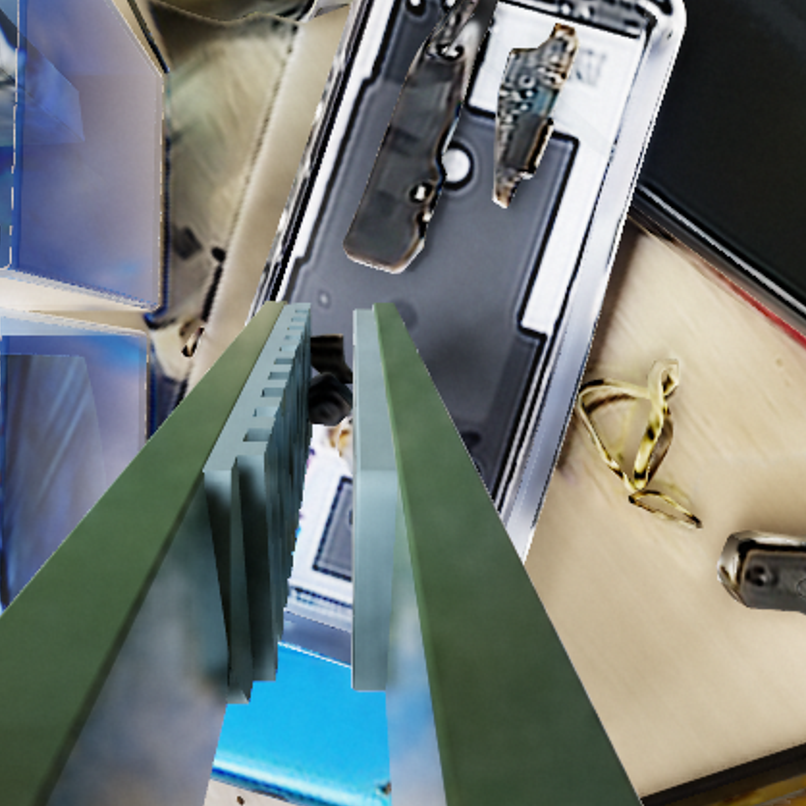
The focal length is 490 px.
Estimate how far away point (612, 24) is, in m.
0.116
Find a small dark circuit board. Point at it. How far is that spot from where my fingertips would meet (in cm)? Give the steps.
Where the fingertips would meet: pixel (329, 372), depth ≈ 8.2 cm
Small dark circuit board: pixel (540, 68), depth ≈ 11.5 cm
Forward = object depth − fingertip depth = 11.5 − 8.2 = 3.3 cm
Right of the fingertips ≈ 4.8 cm
Down from the fingertips ≈ -6.9 cm
Distance = √(forward² + right² + down²) = √(3.3² + 4.8² + (-6.9)²) = 9.0 cm
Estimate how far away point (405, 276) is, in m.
0.118
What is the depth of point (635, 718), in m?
0.129
